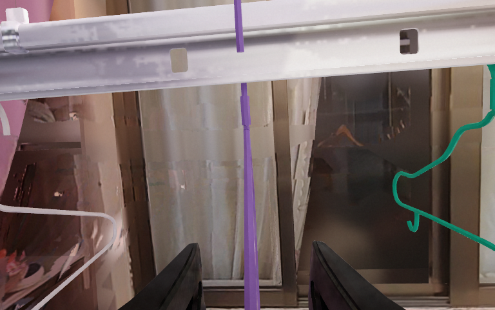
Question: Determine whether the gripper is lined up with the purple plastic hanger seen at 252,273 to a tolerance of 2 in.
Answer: yes

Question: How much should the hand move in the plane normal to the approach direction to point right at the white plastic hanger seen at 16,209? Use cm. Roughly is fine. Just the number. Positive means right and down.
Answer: (-24, 10)

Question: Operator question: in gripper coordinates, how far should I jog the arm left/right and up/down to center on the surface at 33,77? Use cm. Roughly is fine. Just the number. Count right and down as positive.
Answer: (-19, -3)

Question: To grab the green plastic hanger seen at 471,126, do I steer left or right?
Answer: right

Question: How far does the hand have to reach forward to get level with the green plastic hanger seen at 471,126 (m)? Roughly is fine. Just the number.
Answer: 0.18

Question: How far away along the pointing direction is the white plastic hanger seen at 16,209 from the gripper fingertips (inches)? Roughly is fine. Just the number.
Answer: 7

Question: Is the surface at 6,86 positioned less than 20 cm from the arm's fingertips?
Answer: no

